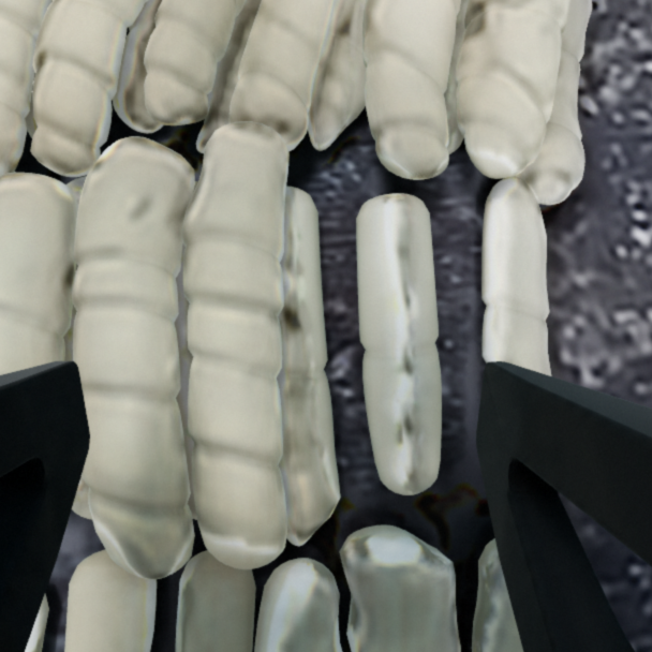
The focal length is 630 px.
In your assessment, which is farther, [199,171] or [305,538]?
[199,171]

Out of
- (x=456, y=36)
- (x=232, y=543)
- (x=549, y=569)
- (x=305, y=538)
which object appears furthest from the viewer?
(x=456, y=36)

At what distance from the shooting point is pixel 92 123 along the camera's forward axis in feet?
0.485

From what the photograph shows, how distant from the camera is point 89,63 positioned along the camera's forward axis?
5.85 inches

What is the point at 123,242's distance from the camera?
13.3 centimetres

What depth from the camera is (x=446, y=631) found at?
13.7 cm

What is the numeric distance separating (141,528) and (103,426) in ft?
0.070

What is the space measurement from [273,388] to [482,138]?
76mm

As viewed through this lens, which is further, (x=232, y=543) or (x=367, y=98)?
(x=367, y=98)

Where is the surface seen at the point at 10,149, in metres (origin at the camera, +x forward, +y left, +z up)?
(0.149, 0.077, 0.043)

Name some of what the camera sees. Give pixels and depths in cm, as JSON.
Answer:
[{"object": "dough roll", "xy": [227, 307], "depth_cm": 13.3}]

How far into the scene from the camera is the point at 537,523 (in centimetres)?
7.6

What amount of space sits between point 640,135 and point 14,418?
0.593 ft

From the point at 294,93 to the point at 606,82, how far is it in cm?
9.9

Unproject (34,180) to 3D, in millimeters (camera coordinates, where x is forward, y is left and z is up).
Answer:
(139, 66, 33)

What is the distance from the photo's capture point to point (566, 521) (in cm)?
7.6

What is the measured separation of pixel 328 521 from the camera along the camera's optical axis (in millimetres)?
156

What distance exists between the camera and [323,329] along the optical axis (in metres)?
0.157
